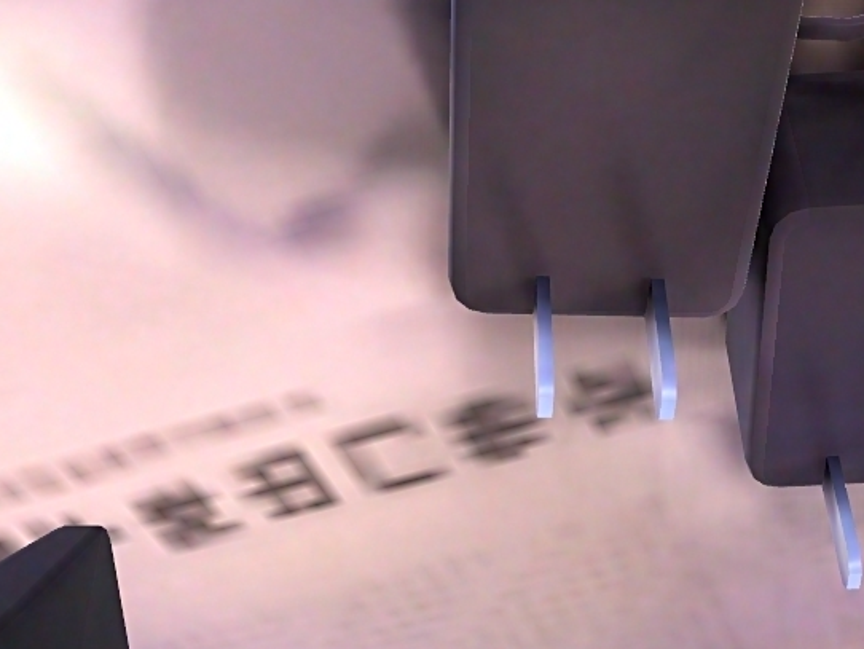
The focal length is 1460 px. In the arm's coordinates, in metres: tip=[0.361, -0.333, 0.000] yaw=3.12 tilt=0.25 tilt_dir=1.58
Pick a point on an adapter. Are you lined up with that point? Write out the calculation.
Adapter: at (568, 102)
Spot straight below the gripper: (554, 32)
Gap right in the image ≈ 0.001 m
Gap up in the image ≈ -0.008 m
Image right, in the arm's axes = (cos(yaw), sin(yaw)) = (cos(3.12), sin(3.12)) = (-1.000, 0.022)
Image up, in the arm's axes = (-sin(yaw), cos(yaw)) = (-0.022, -1.000)
Move = gap right × image right + gap up × image up = 0.001 × (-1.000, 0.022) + (-0.008) × (-0.022, -1.000) = (-0.001, 0.008) m
New position = tip + move = (0.361, -0.333) + (-0.001, 0.008) = (0.360, -0.325) m
Distance to move = √((-0.001)² + 0.008²) = 0.008 m
Lined up (within 0.02 m)? 0.008 < 0.02, so yes
